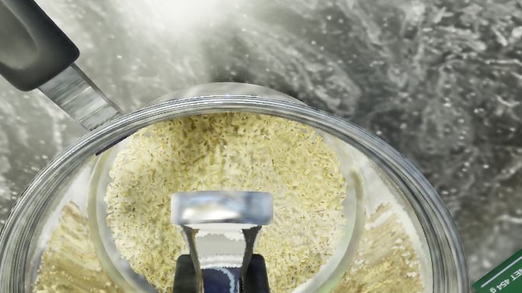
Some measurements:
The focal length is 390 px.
(1) Should the end effector go left or right so it's aligned with the silver pot at <69, 256>?
Solution: left
(2) So how far away from us is the silver pot at <69, 256> in this picture?
Solution: 19.4 centimetres
